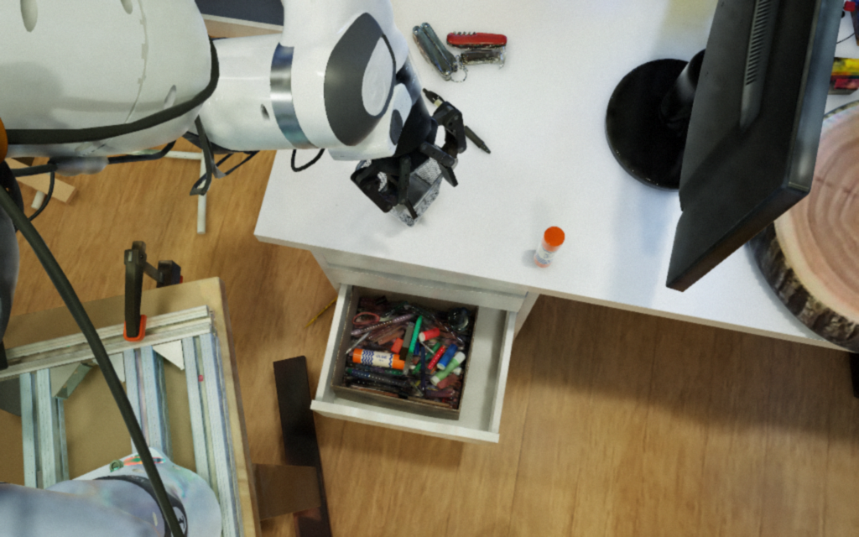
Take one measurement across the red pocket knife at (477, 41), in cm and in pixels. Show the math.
True size ≈ 9.1 cm
Edges: (446, 39), (506, 43)
Size in pixels = √((506 − 446)² + (43 − 39)²) = 60 px
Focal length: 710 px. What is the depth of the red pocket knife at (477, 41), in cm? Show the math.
Distance = focal length × true size ÷ size in pixels = 710 × 9.1 ÷ 60 = 107.7 cm
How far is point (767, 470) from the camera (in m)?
1.615
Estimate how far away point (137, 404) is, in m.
0.868
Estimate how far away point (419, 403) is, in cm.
122.6
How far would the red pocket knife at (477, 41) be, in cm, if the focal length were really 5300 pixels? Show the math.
Distance = focal length × true size ÷ size in pixels = 5300 × 9.1 ÷ 60 = 803.8 cm
